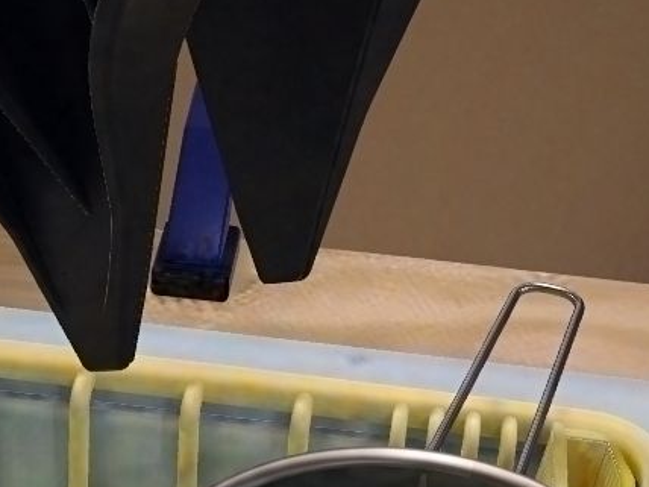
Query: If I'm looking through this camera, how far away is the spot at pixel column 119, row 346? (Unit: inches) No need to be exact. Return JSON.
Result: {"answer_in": 14}
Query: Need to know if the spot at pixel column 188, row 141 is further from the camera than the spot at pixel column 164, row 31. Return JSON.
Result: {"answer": true}
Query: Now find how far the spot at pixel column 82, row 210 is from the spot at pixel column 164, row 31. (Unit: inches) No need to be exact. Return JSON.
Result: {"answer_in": 2}
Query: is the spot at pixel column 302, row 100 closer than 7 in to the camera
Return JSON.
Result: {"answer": false}
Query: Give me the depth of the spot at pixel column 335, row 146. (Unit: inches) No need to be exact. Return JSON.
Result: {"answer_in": 14}
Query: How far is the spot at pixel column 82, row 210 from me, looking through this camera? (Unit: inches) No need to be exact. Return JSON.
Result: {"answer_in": 13}
